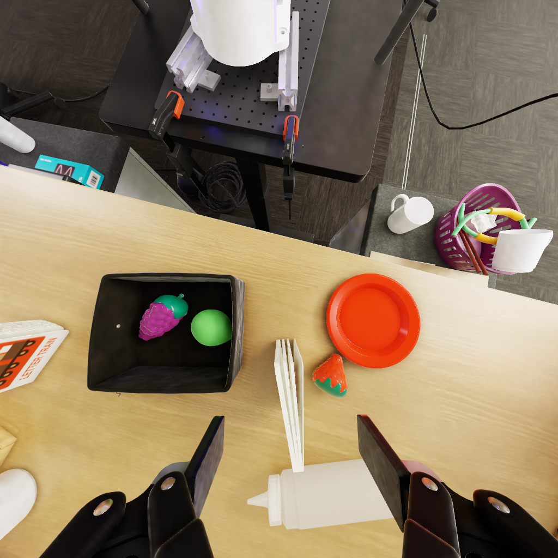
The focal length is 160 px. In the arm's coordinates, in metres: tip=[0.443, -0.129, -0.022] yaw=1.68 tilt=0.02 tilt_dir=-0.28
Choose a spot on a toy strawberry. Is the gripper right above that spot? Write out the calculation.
Toy strawberry: at (332, 372)
Where the gripper would land: (287, 391)
Error right in the picture ~ 0.062 m
Error up in the picture ~ -0.013 m (measured parallel to the ground, though from here the point appears above the landing spot)
Picture right, in the arm's axes = (cos(yaw), sin(yaw)) = (cos(1.68), sin(1.68)) = (-0.109, 0.994)
Picture up, in the arm's axes = (-sin(yaw), cos(yaw)) = (-0.994, -0.109)
Move = error right * picture right + error up * picture up = 0.062 * (-0.109, 0.994) + (-0.013) * (-0.994, -0.109) = (0.006, 0.063) m
Target = tip + move = (0.443, -0.129) + (0.006, 0.063) = (0.449, -0.066) m
Distance to move = sqrt(0.006**2 + 0.063**2) = 0.063 m
Lined up (within 0.02 m)? 0.063 >= 0.02, so no
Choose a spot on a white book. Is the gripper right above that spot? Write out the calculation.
White book: at (295, 405)
Where the gripper would land: (287, 391)
Error right in the picture ~ 0.007 m
Error up in the picture ~ -0.012 m
Picture right, in the arm's axes = (cos(yaw), sin(yaw)) = (cos(1.68), sin(1.68)) = (-0.109, 0.994)
Picture up, in the arm's axes = (-sin(yaw), cos(yaw)) = (-0.994, -0.109)
Move = error right * picture right + error up * picture up = 0.007 * (-0.109, 0.994) + (-0.012) * (-0.994, -0.109) = (0.011, 0.008) m
Target = tip + move = (0.443, -0.129) + (0.011, 0.008) = (0.454, -0.121) m
Distance to move = sqrt(0.011**2 + 0.008**2) = 0.014 m
Lined up (within 0.02 m)? 0.014 < 0.02, so yes
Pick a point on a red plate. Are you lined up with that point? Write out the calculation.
Red plate: at (373, 309)
Where the gripper would land: (287, 391)
Error right in the picture ~ 0.138 m
Error up in the picture ~ 0.066 m
Picture right, in the arm's axes = (cos(yaw), sin(yaw)) = (cos(1.68), sin(1.68)) = (-0.109, 0.994)
Picture up, in the arm's axes = (-sin(yaw), cos(yaw)) = (-0.994, -0.109)
Move = error right * picture right + error up * picture up = 0.138 * (-0.109, 0.994) + 0.066 * (-0.994, -0.109) = (-0.081, 0.130) m
Target = tip + move = (0.443, -0.129) + (-0.081, 0.130) = (0.362, 0.001) m
Distance to move = sqrt((-0.081)**2 + 0.130**2) = 0.153 m
Lined up (within 0.02 m)? 0.153 >= 0.02, so no
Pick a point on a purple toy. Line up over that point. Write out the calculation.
Purple toy: at (153, 318)
Where the gripper would land: (287, 391)
Error right in the picture ~ -0.172 m
Error up in the picture ~ 0.059 m
Picture right, in the arm's axes = (cos(yaw), sin(yaw)) = (cos(1.68), sin(1.68)) = (-0.109, 0.994)
Picture up, in the arm's axes = (-sin(yaw), cos(yaw)) = (-0.994, -0.109)
Move = error right * picture right + error up * picture up = -0.172 * (-0.109, 0.994) + 0.059 * (-0.994, -0.109) = (-0.040, -0.177) m
Target = tip + move = (0.443, -0.129) + (-0.040, -0.177) = (0.403, -0.306) m
Distance to move = sqrt((-0.040)**2 + (-0.177)**2) = 0.181 m
Already lined up (within 0.02 m)? 0.181 >= 0.02, so no
